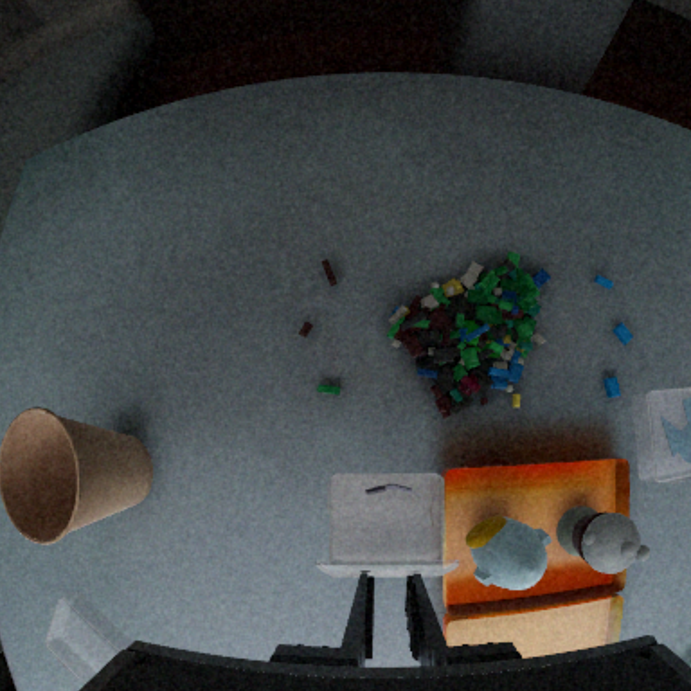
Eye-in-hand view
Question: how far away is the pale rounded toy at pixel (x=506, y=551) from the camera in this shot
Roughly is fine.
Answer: ~17 cm.

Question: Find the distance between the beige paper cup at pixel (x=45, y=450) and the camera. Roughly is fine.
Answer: ~21 cm.

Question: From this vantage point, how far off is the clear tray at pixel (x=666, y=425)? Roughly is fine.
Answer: ~21 cm.

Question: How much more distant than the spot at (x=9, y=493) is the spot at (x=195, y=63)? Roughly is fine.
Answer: ~125 cm.

